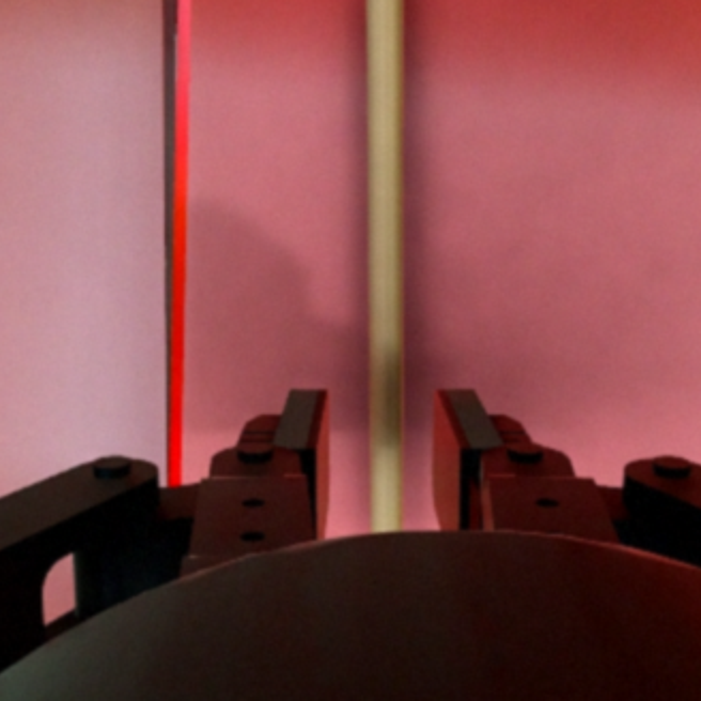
How should I move — left/right, up/down — so the gripper aims at pixel <148, 73> in millimetres?
Answer:
left: 110 mm, then up: 82 mm
Given the gripper's current pointing direction, how far ahead of the fingertips is pixel <148, 73> in millimetres?
Answer:
about 363 mm
Determine the left-right offset of pixel <105, 266> from the fingertips. In millimetres, please.
Answer:
left: 136 mm
Which way is pixel <80, 296> from the fingertips, left or right, and how far in millimetres?
Answer:
left: 150 mm
With 240 mm more along my pointing direction, would I still be short of pixel <80, 296>? (yes/no)
Answer:
yes
